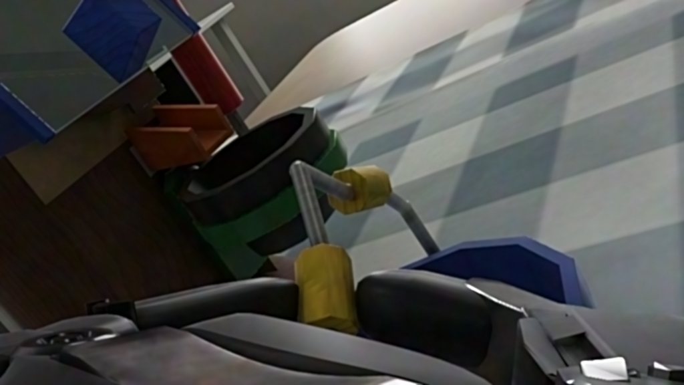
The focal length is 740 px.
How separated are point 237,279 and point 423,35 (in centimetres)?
43.6

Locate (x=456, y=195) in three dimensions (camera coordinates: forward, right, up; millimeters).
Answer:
(366, 56, -1)

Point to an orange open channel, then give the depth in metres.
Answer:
(207, 134), 0.311 metres

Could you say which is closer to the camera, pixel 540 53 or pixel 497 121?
pixel 497 121

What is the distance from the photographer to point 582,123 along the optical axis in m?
0.356

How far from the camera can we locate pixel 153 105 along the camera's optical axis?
32.6 centimetres

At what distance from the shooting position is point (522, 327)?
3.85 inches

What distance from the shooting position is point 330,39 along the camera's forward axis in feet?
3.233

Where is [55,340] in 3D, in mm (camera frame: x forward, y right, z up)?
(91, -35, -18)

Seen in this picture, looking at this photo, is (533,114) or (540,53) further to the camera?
(540,53)

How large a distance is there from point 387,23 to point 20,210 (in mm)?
641

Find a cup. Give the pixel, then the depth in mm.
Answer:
[266,167], 269 mm

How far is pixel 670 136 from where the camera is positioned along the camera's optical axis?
302 mm

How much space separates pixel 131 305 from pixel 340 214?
0.307 m

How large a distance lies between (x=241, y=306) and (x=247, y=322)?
51 millimetres

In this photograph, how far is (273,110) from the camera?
79.3 centimetres

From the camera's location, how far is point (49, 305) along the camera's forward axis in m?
0.294

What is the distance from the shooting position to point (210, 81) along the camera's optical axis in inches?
14.72

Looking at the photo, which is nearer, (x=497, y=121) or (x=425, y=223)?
(x=425, y=223)
